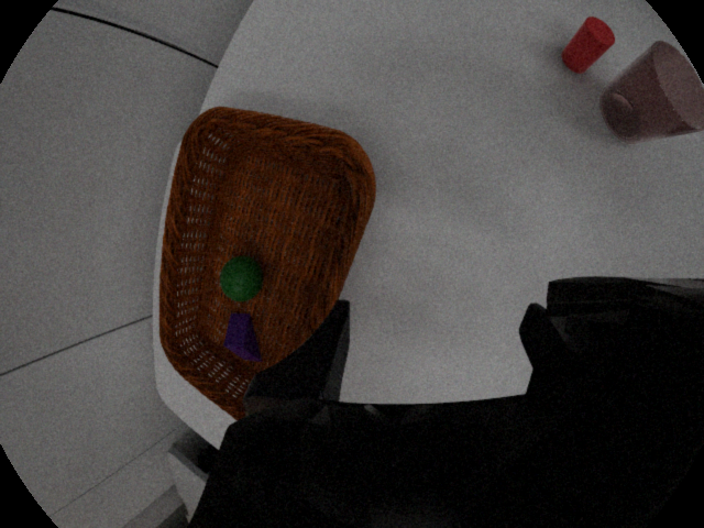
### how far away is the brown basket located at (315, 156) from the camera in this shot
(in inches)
That's 7.6 in.

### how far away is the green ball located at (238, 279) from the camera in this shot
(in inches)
That's 8.7 in.

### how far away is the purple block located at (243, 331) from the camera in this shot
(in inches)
That's 10.4 in.

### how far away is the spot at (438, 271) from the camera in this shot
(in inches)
That's 8.6 in.

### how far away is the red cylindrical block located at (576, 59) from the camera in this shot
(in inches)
That's 4.9 in.

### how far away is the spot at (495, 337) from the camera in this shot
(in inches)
That's 8.4 in.

